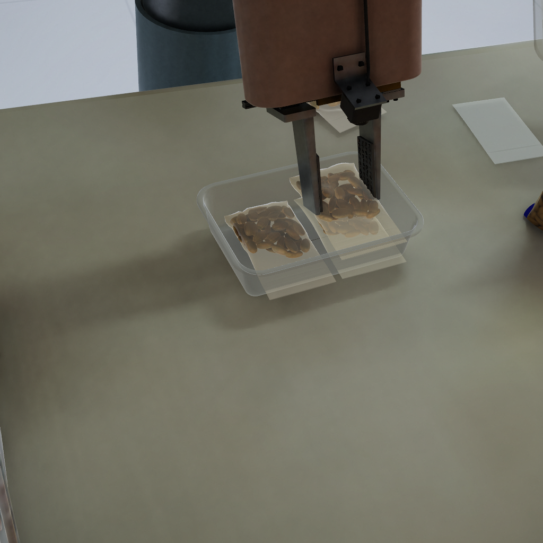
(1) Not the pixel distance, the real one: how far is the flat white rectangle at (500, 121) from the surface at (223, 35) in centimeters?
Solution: 41 centimetres
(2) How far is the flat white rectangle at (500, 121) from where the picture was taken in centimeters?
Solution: 98 centimetres
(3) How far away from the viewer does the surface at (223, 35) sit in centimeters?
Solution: 124 centimetres
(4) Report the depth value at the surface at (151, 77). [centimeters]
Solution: 130 centimetres
